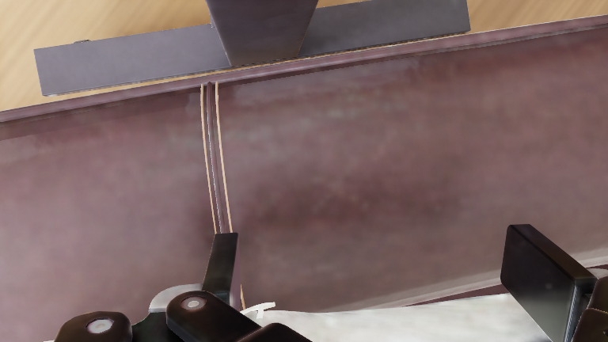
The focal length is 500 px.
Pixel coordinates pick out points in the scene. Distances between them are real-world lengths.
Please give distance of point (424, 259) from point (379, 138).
5.2 cm
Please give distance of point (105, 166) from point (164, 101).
3.4 cm
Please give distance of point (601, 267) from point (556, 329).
31.7 cm
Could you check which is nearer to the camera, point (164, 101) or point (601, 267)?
Point (164, 101)
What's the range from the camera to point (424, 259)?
20.3 cm
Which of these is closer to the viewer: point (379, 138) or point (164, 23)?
Point (379, 138)
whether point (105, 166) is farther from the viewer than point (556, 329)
Yes
